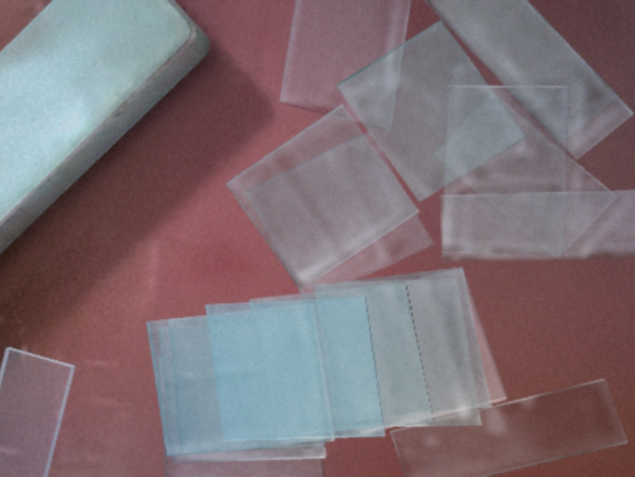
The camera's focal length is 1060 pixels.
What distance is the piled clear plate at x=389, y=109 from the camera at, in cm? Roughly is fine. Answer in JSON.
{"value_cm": 38}
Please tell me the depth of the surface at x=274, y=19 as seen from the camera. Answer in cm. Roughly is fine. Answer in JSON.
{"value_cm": 40}
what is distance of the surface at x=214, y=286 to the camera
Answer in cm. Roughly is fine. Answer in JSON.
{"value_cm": 40}
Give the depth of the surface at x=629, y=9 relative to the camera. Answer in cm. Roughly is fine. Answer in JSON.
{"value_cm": 38}
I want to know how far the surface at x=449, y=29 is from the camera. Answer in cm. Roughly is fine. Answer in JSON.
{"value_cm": 39}
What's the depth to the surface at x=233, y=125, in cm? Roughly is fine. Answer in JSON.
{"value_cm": 40}
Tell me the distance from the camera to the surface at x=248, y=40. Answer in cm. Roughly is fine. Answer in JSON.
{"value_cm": 40}
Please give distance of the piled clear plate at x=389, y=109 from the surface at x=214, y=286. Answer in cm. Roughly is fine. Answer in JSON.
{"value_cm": 9}
